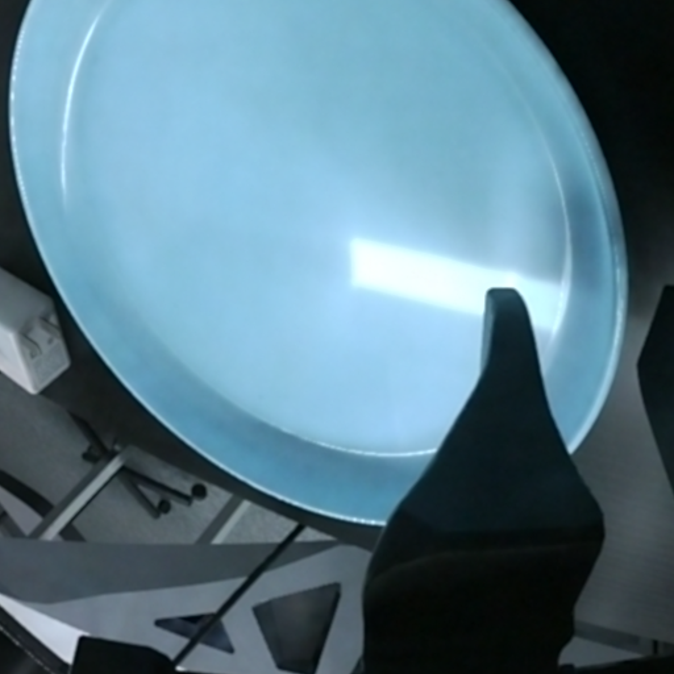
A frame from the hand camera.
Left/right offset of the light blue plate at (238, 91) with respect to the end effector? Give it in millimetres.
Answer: Approximately 74 mm left.
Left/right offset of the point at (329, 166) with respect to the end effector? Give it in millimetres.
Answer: Approximately 51 mm left.
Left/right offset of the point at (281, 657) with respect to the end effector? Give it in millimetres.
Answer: Approximately 103 mm left.
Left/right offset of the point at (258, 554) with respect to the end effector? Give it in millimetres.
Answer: Approximately 121 mm left.
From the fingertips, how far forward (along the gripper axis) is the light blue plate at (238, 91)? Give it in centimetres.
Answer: Around 4.5 cm to go.
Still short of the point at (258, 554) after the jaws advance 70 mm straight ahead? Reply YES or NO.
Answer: YES.
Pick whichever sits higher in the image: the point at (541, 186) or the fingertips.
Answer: In the image, the point at (541, 186) appears higher than the fingertips.
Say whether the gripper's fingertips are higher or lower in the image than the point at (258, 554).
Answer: The gripper's fingertips are higher in the image.
